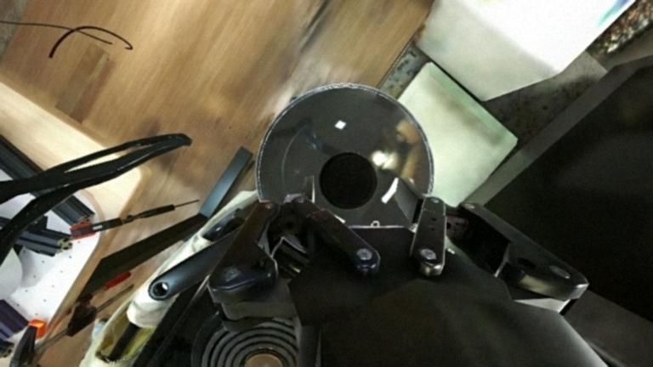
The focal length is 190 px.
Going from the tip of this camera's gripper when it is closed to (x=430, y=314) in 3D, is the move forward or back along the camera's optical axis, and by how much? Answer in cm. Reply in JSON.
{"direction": "back", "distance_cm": 13.6}

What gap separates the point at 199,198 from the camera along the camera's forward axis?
1180 mm

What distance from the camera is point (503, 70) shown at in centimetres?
24.6

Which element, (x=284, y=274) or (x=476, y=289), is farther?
(x=284, y=274)

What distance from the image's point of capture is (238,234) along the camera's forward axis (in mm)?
90

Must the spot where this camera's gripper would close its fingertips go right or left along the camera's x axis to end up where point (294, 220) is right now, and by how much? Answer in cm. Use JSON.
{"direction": "left", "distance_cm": 4.4}

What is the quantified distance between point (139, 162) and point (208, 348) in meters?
0.336

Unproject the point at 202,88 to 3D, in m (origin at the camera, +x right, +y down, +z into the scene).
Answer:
(-0.707, -0.542, 1.095)

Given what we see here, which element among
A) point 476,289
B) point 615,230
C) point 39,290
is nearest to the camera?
point 476,289

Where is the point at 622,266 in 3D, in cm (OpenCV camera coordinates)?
(22.8, 6.4, 14.7)

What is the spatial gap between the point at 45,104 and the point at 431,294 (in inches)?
27.54

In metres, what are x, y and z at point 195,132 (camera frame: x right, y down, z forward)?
(-0.773, -0.298, 1.127)

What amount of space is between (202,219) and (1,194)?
120.9 cm

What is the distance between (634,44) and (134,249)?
4.417ft

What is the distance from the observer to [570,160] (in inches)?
9.40

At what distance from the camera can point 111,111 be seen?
1.099 m

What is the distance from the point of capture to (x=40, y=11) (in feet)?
3.352

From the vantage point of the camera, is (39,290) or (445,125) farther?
(39,290)

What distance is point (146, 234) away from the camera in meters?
1.201

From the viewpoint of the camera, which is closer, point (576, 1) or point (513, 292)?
point (513, 292)

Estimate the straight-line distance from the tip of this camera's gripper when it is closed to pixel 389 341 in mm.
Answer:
140

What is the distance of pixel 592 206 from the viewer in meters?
0.188

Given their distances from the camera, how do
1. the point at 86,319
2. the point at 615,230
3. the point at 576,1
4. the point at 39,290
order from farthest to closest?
the point at 86,319 > the point at 39,290 > the point at 576,1 > the point at 615,230

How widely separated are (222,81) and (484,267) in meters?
1.355

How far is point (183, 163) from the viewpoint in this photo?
114.9 centimetres

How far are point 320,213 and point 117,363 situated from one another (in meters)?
0.592

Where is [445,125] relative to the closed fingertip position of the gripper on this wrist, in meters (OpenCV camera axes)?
(0.167, -0.094, 0.136)
